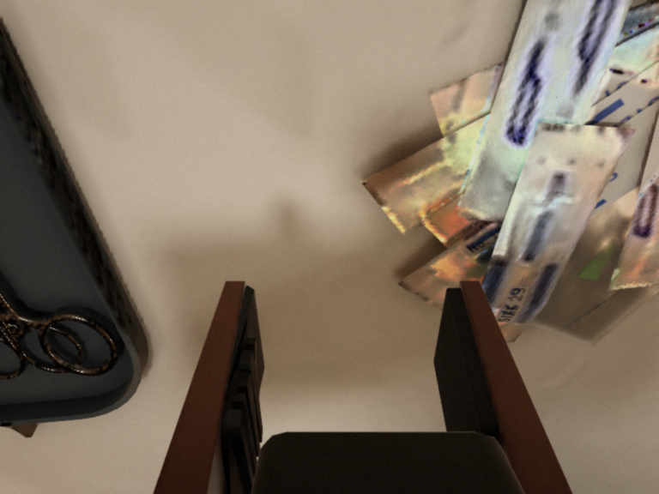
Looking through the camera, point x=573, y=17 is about 5.1 inches away.
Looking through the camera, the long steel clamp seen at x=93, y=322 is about 7.5 inches away.
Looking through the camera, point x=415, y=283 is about 7.4 inches away.
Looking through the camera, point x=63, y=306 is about 7.6 inches away.
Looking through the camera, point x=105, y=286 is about 7.0 inches away.
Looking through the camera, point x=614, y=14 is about 5.1 inches away.
